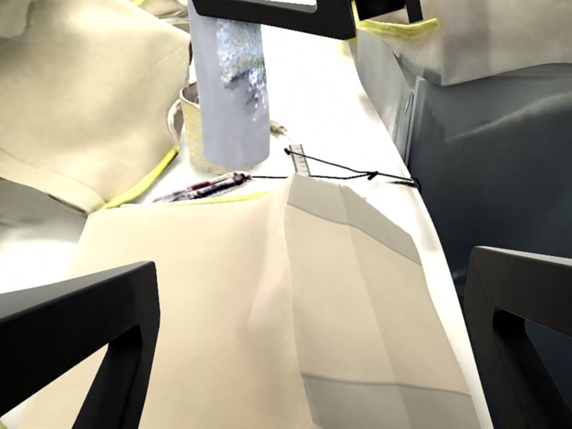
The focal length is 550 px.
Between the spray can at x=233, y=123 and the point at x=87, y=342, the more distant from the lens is the spray can at x=233, y=123.
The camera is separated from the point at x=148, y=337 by 10.3 cm.
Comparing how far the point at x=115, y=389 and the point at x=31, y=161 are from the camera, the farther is the point at x=31, y=161.
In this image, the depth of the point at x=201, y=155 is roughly 61.6 cm.
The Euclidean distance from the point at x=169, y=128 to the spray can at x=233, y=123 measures 37.5 cm.
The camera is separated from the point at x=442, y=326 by 42.5 cm.
